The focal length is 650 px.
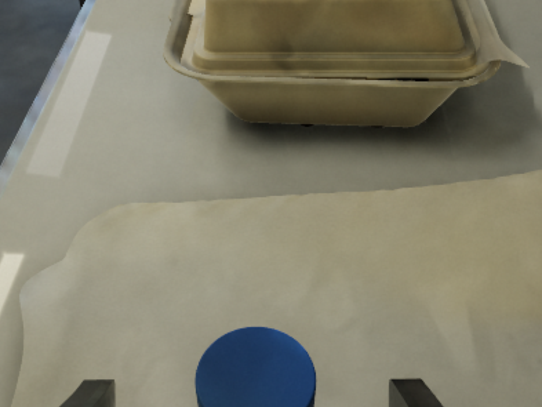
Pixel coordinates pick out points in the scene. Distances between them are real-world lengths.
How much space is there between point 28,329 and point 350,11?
7.04 inches

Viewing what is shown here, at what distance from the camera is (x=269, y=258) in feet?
0.840

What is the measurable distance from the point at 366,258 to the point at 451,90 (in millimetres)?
95

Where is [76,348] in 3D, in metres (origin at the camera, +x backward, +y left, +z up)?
(-0.227, 0.068, -0.051)

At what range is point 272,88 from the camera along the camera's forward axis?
0.296 m

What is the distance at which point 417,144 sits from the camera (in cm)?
31.5

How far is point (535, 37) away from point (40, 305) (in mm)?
317

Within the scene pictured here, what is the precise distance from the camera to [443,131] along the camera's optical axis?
322 mm

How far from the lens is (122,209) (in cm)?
27.5

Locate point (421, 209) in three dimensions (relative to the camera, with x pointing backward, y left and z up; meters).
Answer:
(-0.260, -0.060, -0.002)

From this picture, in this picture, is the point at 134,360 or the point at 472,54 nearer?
the point at 134,360

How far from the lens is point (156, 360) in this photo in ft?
0.742

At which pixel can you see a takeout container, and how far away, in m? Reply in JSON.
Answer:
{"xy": [424, 29], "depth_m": 0.277}

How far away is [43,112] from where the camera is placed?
0.334 m

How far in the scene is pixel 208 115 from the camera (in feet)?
1.091

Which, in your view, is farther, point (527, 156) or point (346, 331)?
point (527, 156)

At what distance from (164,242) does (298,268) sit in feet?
0.184

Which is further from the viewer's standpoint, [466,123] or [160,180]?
[466,123]
